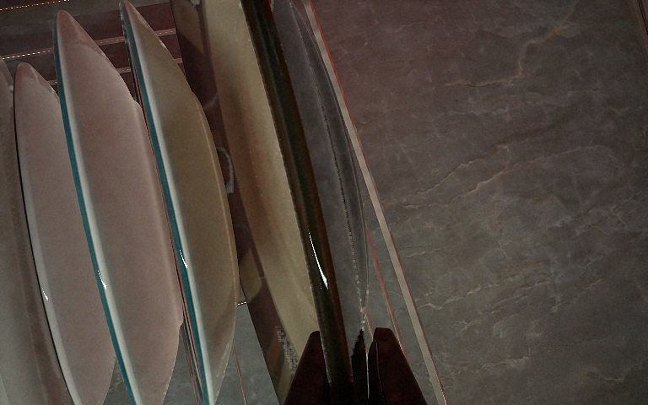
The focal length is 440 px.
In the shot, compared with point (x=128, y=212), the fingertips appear lower.
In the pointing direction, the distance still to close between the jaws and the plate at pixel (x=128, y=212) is 56 millimetres.
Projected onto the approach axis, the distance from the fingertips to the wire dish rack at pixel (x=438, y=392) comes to 71 millimetres.
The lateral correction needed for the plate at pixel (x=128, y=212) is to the left.
